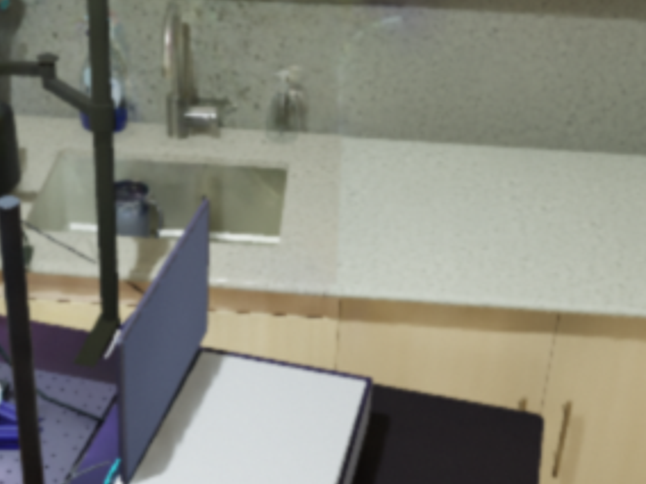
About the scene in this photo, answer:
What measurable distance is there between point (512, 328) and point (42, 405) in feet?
3.095

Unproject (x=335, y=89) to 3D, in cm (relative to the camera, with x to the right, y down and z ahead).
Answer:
(2.9, -35.7, 273.0)

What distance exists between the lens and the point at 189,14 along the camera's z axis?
264.0 centimetres

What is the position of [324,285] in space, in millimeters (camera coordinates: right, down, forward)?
(2, 83, 2259)

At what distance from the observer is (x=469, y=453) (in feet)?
6.217

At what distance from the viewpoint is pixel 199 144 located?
2.716 m

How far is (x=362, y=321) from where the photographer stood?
2.343 metres

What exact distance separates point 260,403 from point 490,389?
0.780m

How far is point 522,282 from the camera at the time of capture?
230.4 centimetres

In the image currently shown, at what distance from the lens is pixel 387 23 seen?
2638 mm

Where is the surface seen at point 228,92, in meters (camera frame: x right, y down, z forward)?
(-0.223, -0.354, 2.741)

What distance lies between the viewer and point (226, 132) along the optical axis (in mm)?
2772

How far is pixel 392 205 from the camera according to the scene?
252.7cm

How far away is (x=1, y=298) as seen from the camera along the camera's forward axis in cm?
234.4
